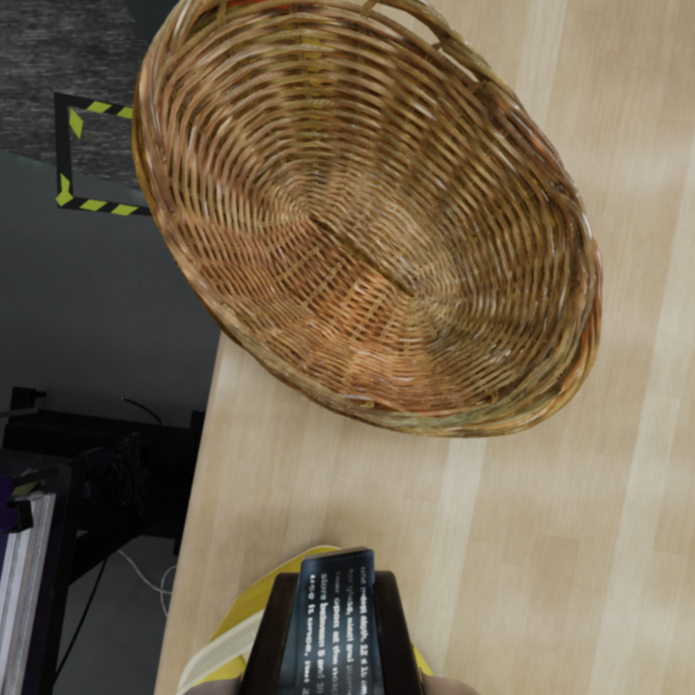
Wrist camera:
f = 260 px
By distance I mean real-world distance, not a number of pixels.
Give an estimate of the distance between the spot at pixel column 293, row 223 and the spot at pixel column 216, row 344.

1.135 m

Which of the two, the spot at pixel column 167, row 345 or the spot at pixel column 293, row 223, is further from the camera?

the spot at pixel column 167, row 345

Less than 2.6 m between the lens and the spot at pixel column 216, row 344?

yes

